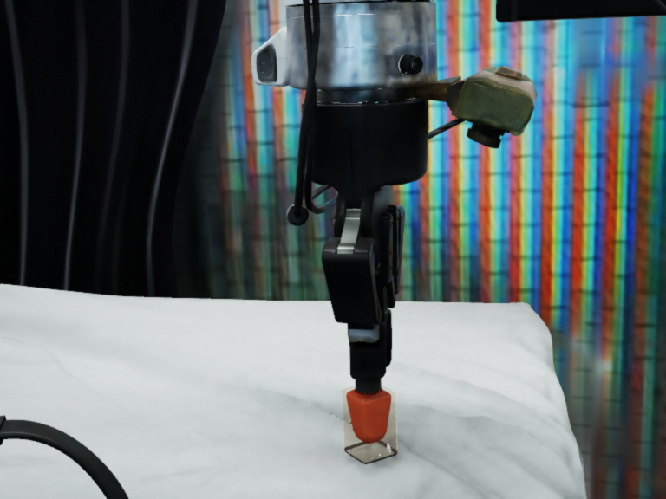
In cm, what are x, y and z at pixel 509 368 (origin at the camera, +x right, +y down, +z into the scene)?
(14.8, 10.0, 76.4)

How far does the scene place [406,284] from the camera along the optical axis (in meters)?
1.375

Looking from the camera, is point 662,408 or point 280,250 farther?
point 280,250

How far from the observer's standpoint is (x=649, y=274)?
49.59 inches

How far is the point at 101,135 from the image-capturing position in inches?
50.79

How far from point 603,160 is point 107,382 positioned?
2.524 ft

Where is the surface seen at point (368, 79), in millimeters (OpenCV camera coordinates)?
(20, -94, 502)

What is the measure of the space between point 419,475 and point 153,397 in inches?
9.99

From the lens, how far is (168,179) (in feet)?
4.138

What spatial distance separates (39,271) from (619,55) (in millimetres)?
879

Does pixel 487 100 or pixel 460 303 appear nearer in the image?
pixel 487 100

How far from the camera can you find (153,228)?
50.42 inches

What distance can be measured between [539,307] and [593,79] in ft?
1.087

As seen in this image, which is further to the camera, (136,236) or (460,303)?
(136,236)

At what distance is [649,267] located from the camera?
49.50 inches

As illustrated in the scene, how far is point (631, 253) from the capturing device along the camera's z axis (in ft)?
4.136

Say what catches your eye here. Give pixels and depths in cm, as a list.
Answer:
- black bag (87, 456): 40.2 cm
- orange red nail polish (366, 435): 58.0 cm

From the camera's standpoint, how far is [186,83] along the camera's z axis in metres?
1.211
